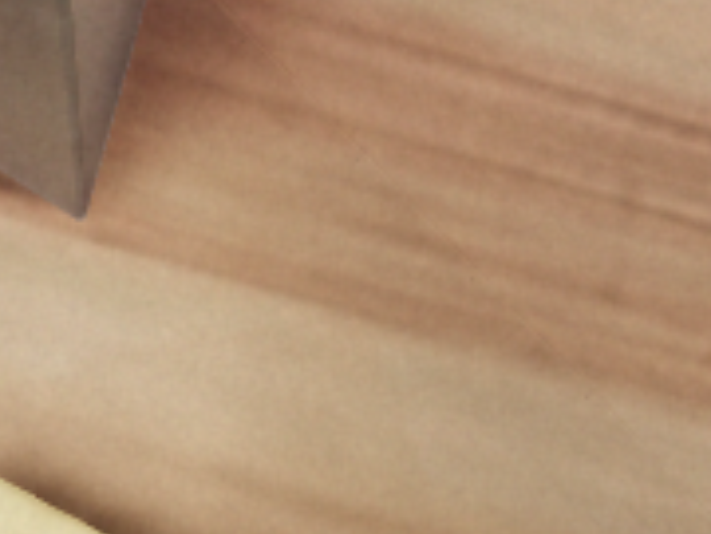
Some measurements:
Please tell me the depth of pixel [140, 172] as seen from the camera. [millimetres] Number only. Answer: 196
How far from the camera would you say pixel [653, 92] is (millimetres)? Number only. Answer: 201
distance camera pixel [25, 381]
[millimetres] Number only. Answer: 192
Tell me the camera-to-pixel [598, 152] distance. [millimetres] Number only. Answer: 200
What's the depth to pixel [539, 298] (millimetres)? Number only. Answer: 197
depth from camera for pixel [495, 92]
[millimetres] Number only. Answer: 200
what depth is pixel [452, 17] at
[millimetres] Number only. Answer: 201
